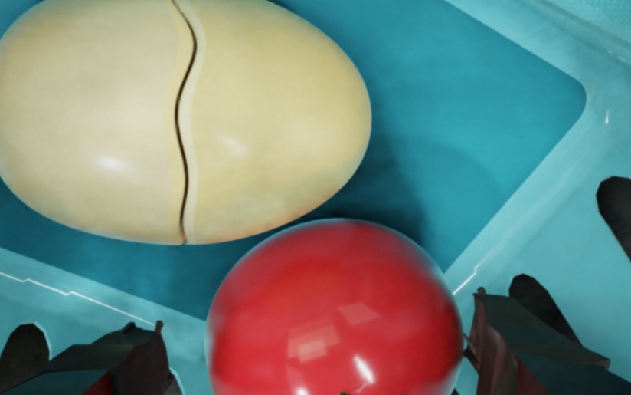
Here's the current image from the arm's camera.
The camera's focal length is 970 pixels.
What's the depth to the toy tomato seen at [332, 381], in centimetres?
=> 17.2 centimetres.
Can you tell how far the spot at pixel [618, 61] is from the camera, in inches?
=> 7.4 inches.
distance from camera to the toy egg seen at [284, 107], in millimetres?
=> 144 millimetres.
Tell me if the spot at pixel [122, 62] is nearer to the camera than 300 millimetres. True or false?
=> True.
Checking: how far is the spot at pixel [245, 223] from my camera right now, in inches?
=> 6.0 inches.
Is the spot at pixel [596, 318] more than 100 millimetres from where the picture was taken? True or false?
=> True.
